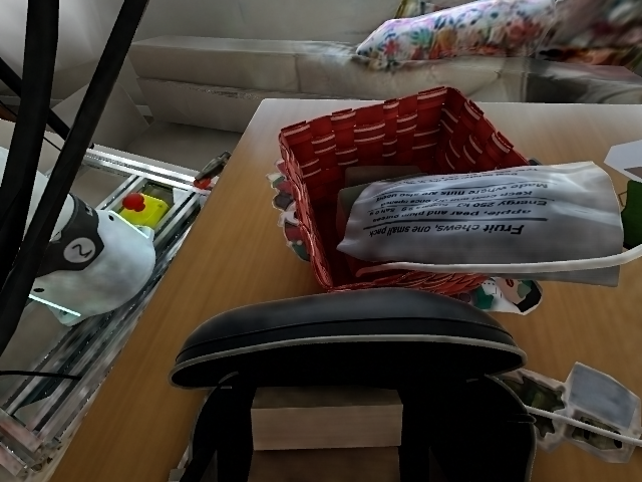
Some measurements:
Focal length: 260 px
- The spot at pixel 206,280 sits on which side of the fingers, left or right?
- left
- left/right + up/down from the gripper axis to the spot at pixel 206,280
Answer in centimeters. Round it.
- 10 cm left, 6 cm up
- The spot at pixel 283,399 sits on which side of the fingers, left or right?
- left
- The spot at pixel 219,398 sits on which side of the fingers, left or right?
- left
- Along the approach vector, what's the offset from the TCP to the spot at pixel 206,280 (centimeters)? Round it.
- approx. 10 cm
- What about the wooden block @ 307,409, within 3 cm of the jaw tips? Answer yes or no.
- yes
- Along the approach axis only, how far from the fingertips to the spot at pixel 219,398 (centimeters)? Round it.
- approx. 3 cm
